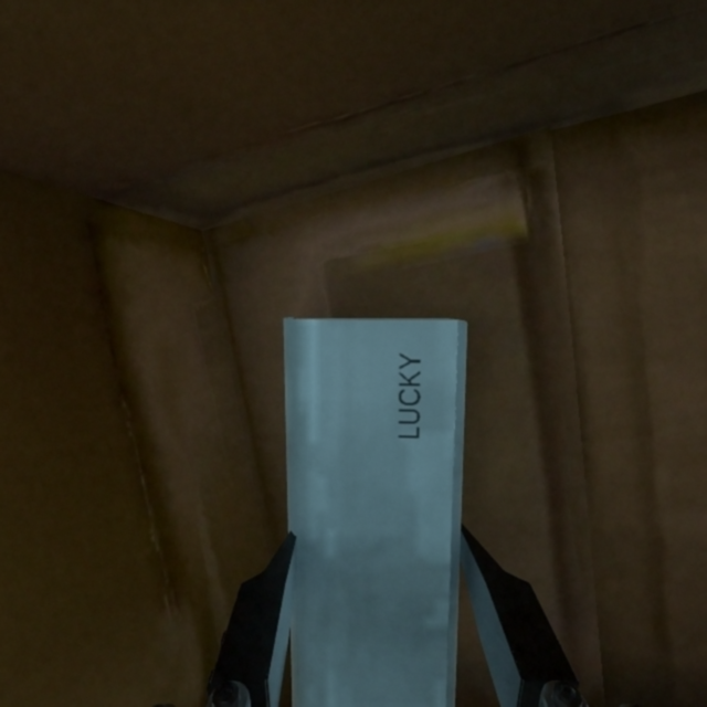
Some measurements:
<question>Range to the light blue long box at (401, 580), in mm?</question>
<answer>In this image, the depth of the light blue long box at (401, 580) is roughly 128 millimetres.</answer>
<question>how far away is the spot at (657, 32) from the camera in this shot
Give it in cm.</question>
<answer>In camera coordinates, the spot at (657, 32) has a depth of 9.0 centimetres.</answer>
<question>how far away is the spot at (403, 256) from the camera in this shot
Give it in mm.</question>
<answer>The z-distance from the camera to the spot at (403, 256) is 153 millimetres.</answer>
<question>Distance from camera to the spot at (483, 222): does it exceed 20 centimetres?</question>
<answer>no</answer>
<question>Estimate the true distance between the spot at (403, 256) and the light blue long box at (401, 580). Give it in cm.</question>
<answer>Measured in 3D, the distance from the spot at (403, 256) to the light blue long box at (401, 580) is 11.2 centimetres.</answer>
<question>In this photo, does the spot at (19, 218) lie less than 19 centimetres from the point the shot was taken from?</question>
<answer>yes</answer>
